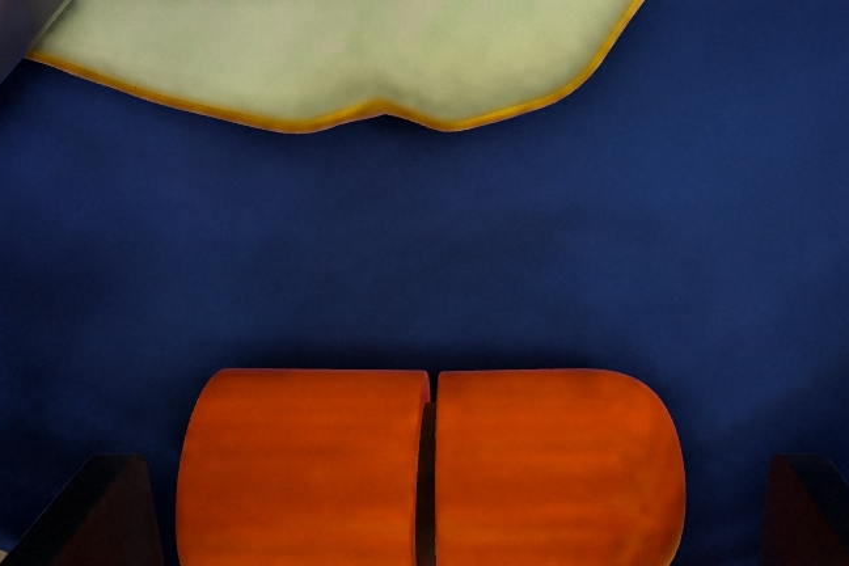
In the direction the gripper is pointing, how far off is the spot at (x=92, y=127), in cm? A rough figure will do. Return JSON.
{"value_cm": 2}
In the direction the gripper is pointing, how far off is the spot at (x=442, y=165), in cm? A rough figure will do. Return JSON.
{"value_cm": 2}
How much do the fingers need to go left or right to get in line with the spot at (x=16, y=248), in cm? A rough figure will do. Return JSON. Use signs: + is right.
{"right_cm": -7}
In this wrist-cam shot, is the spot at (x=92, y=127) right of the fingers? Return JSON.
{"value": false}
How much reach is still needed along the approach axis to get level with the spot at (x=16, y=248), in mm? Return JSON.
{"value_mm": 15}
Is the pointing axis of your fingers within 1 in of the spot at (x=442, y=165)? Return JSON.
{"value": false}
